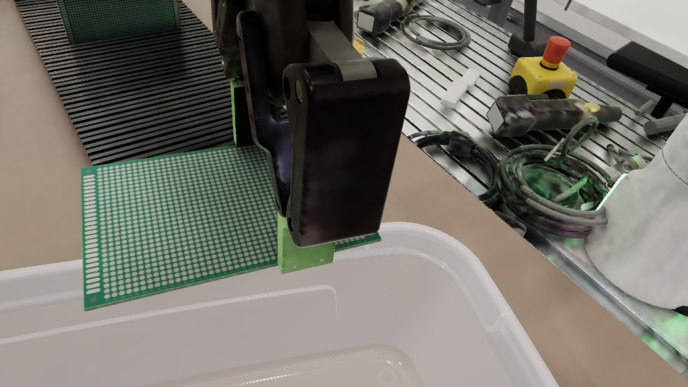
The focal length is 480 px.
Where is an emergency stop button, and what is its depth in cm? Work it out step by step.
Position in the image: (557, 74)
Opposite edges: (516, 62), (571, 70)
Span in the image = √((571 - 516)² + (70 - 62)²) = 56 px
Real span ≈ 8.9 cm
Depth = focal length × real span / span in the image = 480 × 8.9 / 56 = 76.3 cm
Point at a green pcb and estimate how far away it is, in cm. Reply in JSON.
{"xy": [202, 209], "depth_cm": 21.6}
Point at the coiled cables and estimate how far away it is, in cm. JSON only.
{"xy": [525, 147], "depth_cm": 68.3}
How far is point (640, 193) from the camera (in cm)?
52.0
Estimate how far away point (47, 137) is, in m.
0.442
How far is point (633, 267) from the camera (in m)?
0.531
